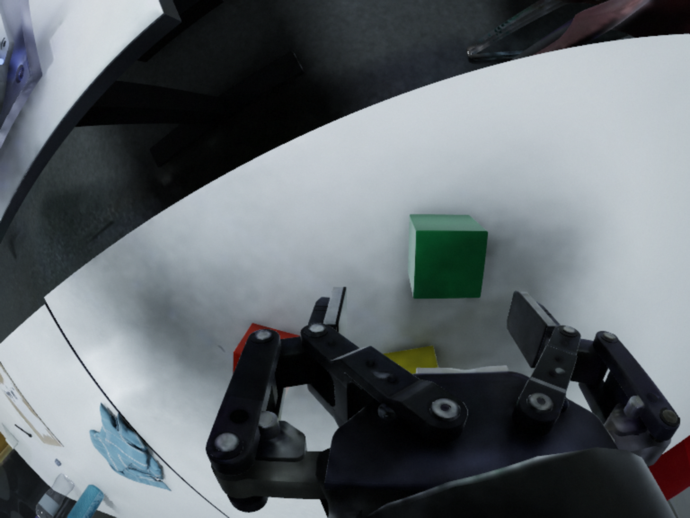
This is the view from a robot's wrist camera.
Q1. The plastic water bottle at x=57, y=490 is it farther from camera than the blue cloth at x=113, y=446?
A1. yes

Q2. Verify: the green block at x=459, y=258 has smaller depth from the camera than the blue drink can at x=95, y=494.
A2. yes

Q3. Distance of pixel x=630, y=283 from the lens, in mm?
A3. 247 mm

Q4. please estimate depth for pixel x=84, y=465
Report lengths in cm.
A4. 56 cm

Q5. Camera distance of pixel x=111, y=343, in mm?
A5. 345 mm

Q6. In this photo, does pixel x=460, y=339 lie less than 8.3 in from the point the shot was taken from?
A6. no

